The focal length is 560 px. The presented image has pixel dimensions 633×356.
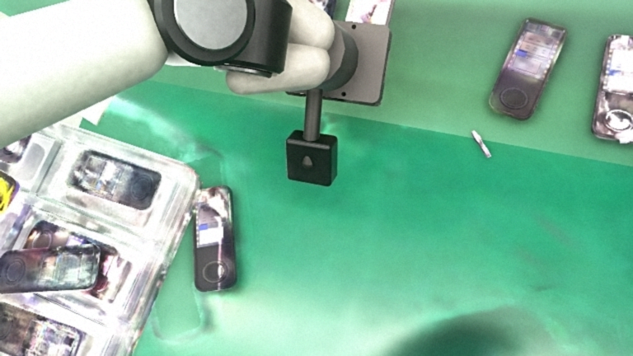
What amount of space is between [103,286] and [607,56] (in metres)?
0.563

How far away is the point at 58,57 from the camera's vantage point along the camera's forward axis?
0.923 feet

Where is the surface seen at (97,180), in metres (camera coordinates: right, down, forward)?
(-0.239, 0.003, 0.612)

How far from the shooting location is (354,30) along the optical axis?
47.4 cm

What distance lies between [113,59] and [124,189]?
32.9cm

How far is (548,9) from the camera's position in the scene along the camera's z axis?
603mm

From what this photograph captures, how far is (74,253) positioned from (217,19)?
1.193ft

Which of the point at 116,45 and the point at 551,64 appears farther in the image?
the point at 551,64

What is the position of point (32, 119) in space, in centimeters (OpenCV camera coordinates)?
(-14.4, -3.0, 28.5)

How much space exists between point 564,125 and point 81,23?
462mm

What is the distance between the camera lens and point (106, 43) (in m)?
0.294

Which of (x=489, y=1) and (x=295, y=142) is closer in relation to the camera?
(x=295, y=142)

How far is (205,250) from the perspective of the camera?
0.601m

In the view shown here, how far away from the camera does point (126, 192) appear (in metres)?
0.602

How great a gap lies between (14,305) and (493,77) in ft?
1.845

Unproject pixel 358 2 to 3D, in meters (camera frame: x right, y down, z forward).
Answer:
(0.044, -0.187, 0.598)

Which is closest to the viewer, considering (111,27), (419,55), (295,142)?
(111,27)

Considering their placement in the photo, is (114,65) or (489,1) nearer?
(114,65)

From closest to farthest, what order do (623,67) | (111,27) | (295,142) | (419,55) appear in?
1. (111,27)
2. (295,142)
3. (623,67)
4. (419,55)

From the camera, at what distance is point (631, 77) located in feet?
1.820

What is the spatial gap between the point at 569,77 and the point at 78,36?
481 millimetres

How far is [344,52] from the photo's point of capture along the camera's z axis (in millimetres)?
433

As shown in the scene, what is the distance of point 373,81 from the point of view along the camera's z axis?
471mm
